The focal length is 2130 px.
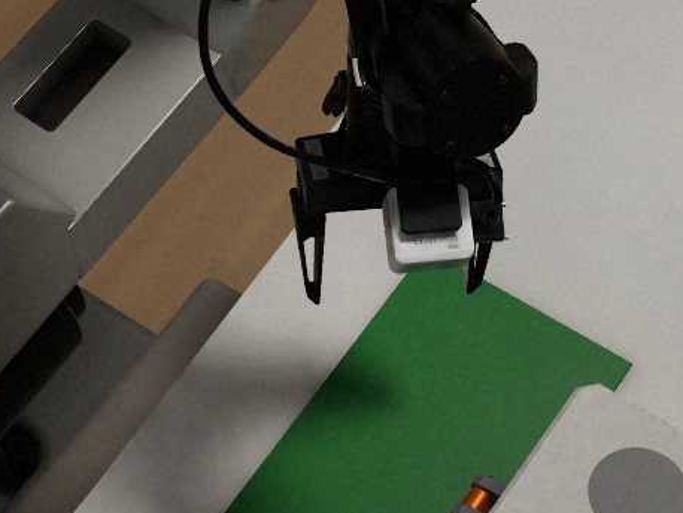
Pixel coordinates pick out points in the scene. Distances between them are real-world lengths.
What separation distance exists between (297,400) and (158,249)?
958 millimetres

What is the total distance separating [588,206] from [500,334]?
0.373ft

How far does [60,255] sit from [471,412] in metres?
0.297

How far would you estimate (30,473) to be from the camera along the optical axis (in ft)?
6.214

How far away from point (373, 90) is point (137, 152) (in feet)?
1.273

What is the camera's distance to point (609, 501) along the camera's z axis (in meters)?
1.043

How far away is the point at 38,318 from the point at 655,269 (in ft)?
1.310

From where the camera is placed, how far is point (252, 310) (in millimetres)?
1328

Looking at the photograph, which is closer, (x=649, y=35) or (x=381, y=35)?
(x=381, y=35)

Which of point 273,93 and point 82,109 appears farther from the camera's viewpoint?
point 273,93

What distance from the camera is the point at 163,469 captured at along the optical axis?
1.272 m

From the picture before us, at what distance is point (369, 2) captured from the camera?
108.1cm

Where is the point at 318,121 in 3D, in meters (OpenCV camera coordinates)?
(-0.025, -0.147, 2.318)

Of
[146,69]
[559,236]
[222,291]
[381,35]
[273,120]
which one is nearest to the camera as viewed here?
[381,35]

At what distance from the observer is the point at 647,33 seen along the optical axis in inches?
56.62

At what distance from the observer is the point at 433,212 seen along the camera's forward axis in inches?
42.38

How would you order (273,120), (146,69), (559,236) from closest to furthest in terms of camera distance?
(559,236) < (146,69) < (273,120)

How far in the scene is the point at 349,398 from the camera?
1.291 metres

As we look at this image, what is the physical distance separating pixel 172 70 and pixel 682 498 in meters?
0.551

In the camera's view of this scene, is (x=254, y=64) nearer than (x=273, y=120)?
Yes

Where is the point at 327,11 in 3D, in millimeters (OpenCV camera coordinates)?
(-16, -275, 2396)

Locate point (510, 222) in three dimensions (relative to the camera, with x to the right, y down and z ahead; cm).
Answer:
(10.8, -2.1, 136.1)

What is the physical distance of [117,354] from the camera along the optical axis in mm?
1867
